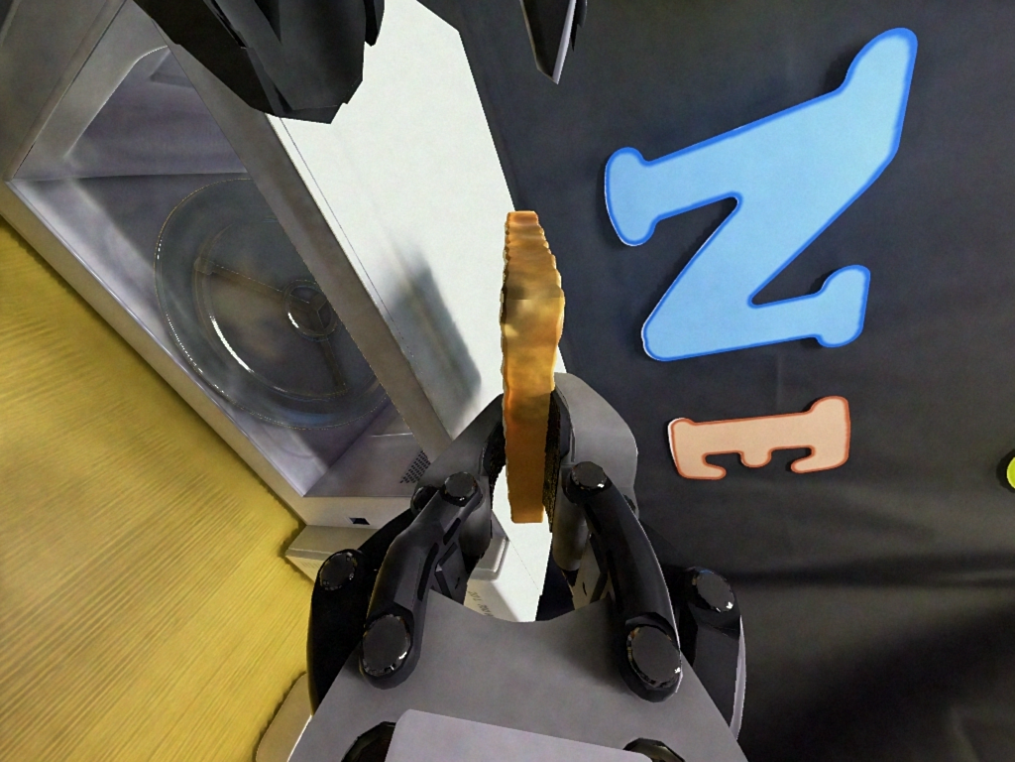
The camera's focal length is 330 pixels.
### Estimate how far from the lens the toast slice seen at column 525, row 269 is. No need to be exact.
8 cm.

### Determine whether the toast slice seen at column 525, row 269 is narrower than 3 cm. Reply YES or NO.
YES

